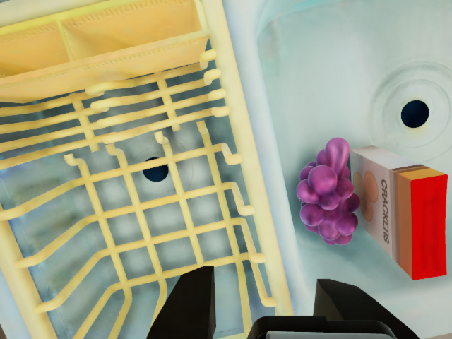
Query: How far is the yellow dish rack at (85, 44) laterally from where the fingertips are?
a: left: 79 millimeters b: right: 79 millimeters
Result: a
Query: how far is the hand from the purple grapes at the finger tips
a: 72 millimeters b: 137 millimeters
Result: a
Query: Which way is the point at (117, 313) from the fingertips, left or right, and how far?
a: right: 85 millimeters b: left: 85 millimeters
Result: b
Query: Distance, please: fingertips to the point at (366, 54).
a: 37 millimeters b: 156 millimeters c: 18 millimeters d: 76 millimeters
Result: b
Query: what sideways move puts the gripper in line with the point at (88, 178)?
a: left: 99 millimeters b: right: 99 millimeters
Result: a
